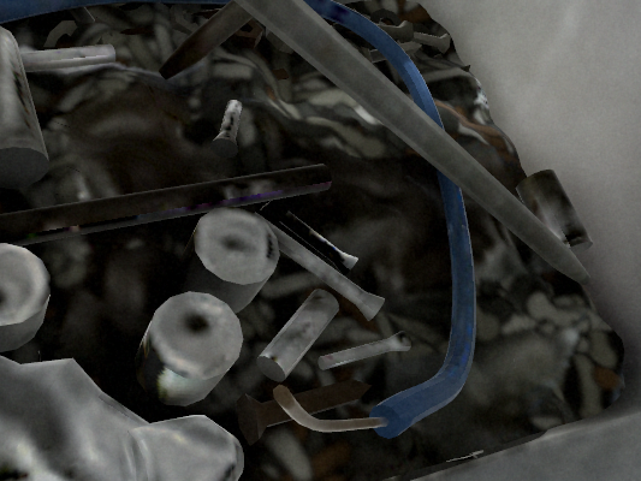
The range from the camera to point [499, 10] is 184 mm.
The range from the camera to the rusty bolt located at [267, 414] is 107 mm.
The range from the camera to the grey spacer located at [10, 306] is 92 mm.
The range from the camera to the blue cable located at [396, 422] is 83 mm.
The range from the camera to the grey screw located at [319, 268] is 127 mm.
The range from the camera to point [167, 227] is 124 mm.
